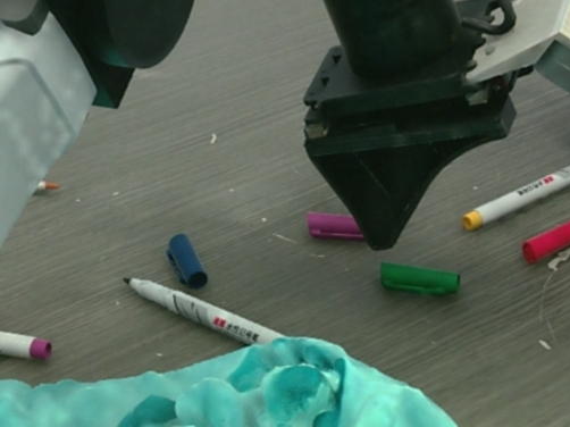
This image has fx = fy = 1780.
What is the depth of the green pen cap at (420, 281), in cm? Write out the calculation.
Real span: about 4.1 cm
Edges: (380, 275), (458, 287)
Span in pixels = sqrt((458 - 380)^2 + (287 - 275)^2) = 79 px
Distance from the camera = focal length * real span / span in pixels = 1780 * 4.1 / 79 = 92.4 cm
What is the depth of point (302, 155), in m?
1.062
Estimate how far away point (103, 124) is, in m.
1.097
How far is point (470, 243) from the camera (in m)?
0.963
